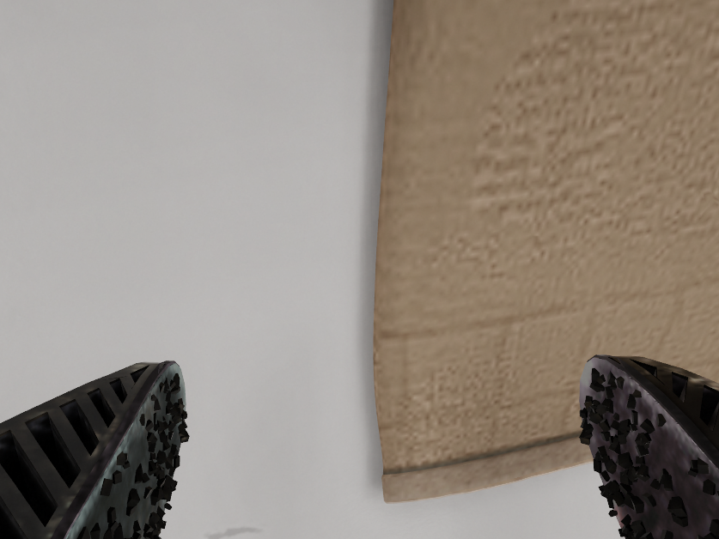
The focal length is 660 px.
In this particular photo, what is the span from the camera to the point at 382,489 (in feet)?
0.744

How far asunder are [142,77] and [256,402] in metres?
0.097

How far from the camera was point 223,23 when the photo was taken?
134 mm

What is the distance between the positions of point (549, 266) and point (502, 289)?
0.046 ft

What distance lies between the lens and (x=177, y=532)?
0.694 ft

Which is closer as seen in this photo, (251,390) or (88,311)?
(88,311)

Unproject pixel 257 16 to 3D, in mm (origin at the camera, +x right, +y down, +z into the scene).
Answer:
(-21, -51, 135)

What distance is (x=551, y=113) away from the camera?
0.522 feet

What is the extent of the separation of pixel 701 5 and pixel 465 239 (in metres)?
0.073

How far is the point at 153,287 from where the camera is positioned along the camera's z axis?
16.1 cm

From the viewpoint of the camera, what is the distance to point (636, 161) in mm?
175

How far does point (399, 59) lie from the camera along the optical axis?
0.142 meters

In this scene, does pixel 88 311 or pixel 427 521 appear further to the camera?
pixel 427 521

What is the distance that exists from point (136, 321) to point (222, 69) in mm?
67

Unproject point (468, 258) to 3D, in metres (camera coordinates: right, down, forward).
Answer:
(0.028, -0.003, 0.175)

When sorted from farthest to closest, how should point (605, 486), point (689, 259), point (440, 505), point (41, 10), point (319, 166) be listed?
1. point (440, 505)
2. point (689, 259)
3. point (319, 166)
4. point (41, 10)
5. point (605, 486)

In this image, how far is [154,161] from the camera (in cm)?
14.5

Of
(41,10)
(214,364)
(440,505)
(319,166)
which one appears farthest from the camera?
(440,505)

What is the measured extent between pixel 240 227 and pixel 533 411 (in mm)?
116

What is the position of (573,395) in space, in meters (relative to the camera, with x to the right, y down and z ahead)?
(0.069, 0.041, 0.217)

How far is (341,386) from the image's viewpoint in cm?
19.6

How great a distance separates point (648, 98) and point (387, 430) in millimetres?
115

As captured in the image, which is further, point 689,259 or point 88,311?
point 689,259
